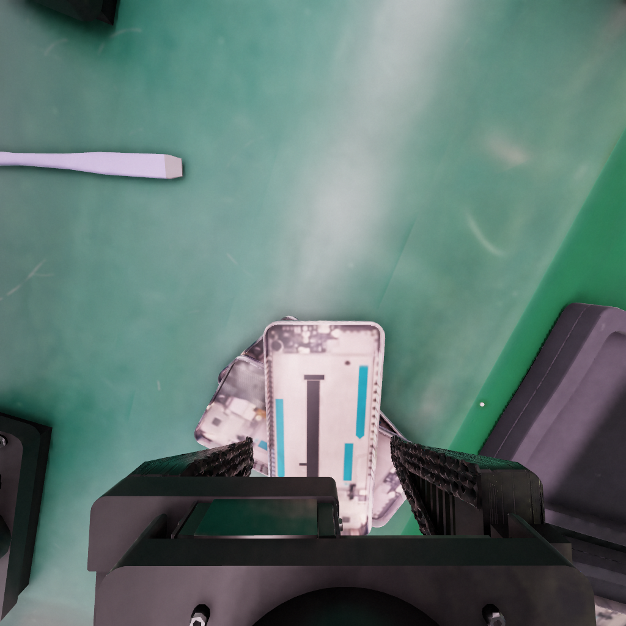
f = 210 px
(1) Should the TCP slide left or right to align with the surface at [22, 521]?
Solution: left
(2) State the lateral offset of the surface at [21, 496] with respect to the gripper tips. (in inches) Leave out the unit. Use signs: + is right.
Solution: -9.1
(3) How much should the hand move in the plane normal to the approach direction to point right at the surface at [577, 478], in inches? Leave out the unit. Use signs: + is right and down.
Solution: (+7.8, +1.5)
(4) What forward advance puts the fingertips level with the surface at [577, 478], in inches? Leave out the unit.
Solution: 1.1
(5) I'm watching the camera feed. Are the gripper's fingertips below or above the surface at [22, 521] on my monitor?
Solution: above
